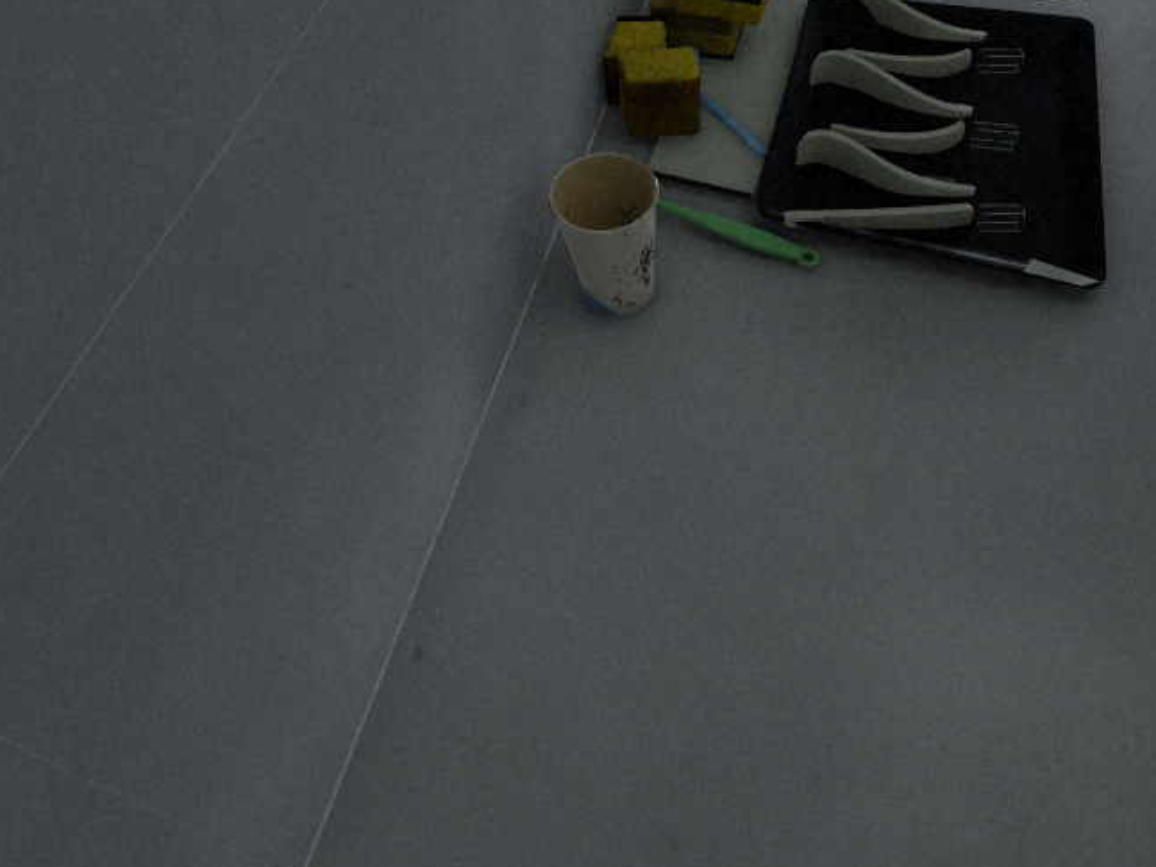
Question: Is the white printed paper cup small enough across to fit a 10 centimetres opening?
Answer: yep

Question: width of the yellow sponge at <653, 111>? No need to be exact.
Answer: 7 centimetres

